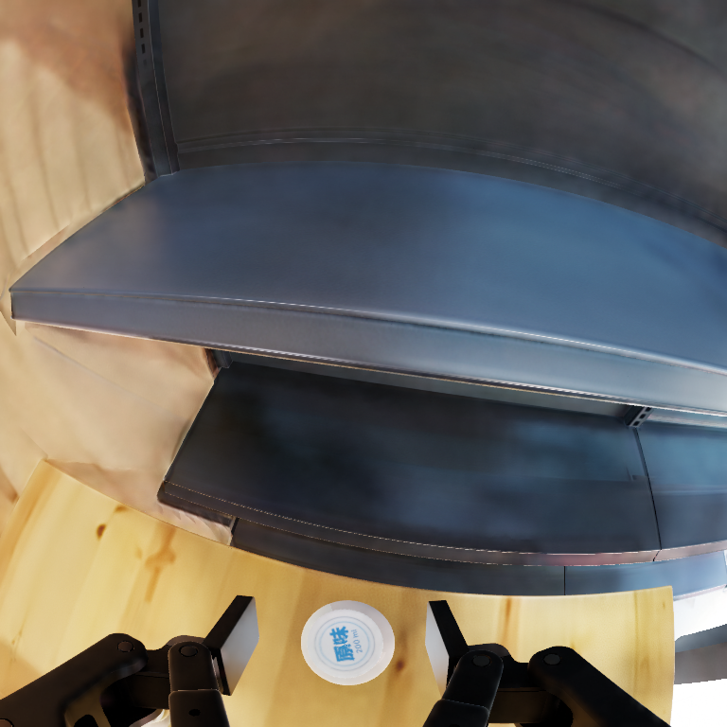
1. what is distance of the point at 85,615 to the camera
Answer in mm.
Somewhere near 216 millimeters.
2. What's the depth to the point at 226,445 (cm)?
Depth: 60.1 centimeters.
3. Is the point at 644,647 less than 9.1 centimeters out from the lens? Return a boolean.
false
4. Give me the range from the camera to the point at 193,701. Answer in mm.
It's about 45 millimeters away.
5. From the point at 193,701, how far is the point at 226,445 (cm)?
That's roughly 59.8 centimeters.
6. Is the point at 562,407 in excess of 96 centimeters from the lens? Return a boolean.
false
